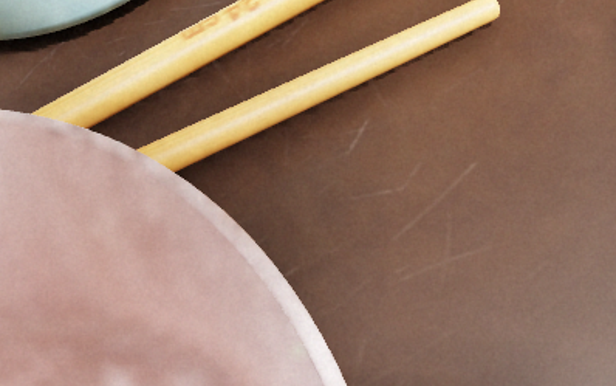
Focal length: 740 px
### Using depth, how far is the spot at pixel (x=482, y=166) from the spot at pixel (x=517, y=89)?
1.8 centimeters.

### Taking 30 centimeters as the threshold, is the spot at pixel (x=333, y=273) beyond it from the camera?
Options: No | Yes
No

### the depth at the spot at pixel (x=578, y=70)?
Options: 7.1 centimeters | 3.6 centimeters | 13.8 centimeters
13.8 centimeters

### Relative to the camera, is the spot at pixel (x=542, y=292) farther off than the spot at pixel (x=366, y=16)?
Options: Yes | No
No

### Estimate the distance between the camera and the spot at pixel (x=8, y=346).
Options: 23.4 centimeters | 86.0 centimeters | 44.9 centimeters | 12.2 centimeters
12.2 centimeters

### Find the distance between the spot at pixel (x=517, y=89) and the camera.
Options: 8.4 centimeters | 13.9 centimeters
13.9 centimeters

